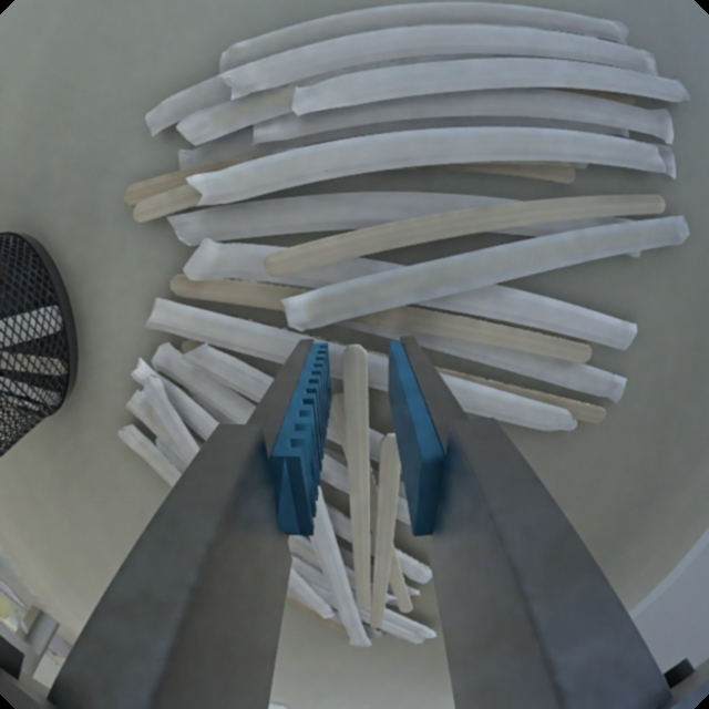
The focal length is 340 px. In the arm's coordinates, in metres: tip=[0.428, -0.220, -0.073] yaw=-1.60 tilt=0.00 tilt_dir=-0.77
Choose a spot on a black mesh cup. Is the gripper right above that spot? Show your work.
Black mesh cup: pixel (19, 270)
Where the gripper would land: (357, 363)
Gap right in the image: about -0.139 m
Gap up in the image: about 0.041 m
Image right, in the arm's axes = (cos(yaw), sin(yaw)) = (cos(-1.60), sin(-1.60)) = (-0.029, -1.000)
Image up, in the arm's axes = (-sin(yaw), cos(yaw)) = (1.000, -0.029)
Move = gap right * image right + gap up * image up = -0.139 * (-0.029, -1.000) + 0.041 * (1.000, -0.029) = (0.045, 0.138) m
Target = tip + move = (0.428, -0.220) + (0.045, 0.138) = (0.473, -0.082) m
Distance to move = sqrt(0.045^2 + 0.138^2) = 0.145 m
Lined up (within 0.02 m)? 0.145 >= 0.02, so no
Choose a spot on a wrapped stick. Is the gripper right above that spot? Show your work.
Wrapped stick: pixel (386, 89)
Where the gripper would land: (357, 363)
Gap right in the image: about 0.010 m
Gap up in the image: about 0.074 m
Image right, in the arm's axes = (cos(yaw), sin(yaw)) = (cos(-1.60), sin(-1.60)) = (-0.029, -1.000)
Image up, in the arm's axes = (-sin(yaw), cos(yaw)) = (1.000, -0.029)
Move = gap right * image right + gap up * image up = 0.010 * (-0.029, -1.000) + 0.074 * (1.000, -0.029) = (0.074, -0.012) m
Target = tip + move = (0.428, -0.220) + (0.074, -0.012) = (0.502, -0.232) m
Distance to move = sqrt(0.074^2 + (-0.012)^2) = 0.075 m
Lined up (within 0.02 m)? 0.075 >= 0.02, so no
